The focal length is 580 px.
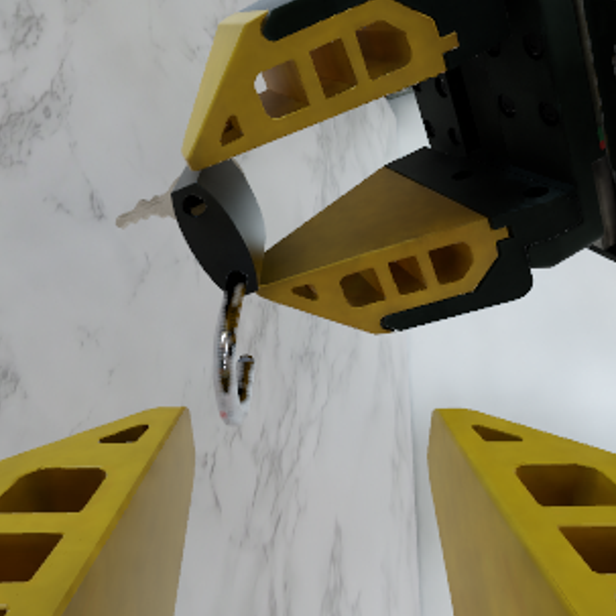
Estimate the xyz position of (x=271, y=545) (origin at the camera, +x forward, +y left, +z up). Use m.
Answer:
(0.337, 0.021, -0.126)

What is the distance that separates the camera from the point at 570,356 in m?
0.553

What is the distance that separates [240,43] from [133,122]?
7.42 inches

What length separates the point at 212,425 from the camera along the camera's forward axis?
305mm

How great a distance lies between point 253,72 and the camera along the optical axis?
11.6 centimetres

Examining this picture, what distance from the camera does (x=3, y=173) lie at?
0.690 feet

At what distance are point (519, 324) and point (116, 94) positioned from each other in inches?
17.94

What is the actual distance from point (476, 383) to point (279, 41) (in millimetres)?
516

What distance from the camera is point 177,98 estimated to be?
1.048 ft

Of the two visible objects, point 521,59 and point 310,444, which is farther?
point 310,444

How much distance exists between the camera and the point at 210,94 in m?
0.124

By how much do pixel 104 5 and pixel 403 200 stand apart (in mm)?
214

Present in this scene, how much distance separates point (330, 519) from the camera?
0.405 m

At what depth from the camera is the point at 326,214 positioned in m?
0.169

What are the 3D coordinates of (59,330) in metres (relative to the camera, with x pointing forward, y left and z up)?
(0.226, 0.097, -0.007)
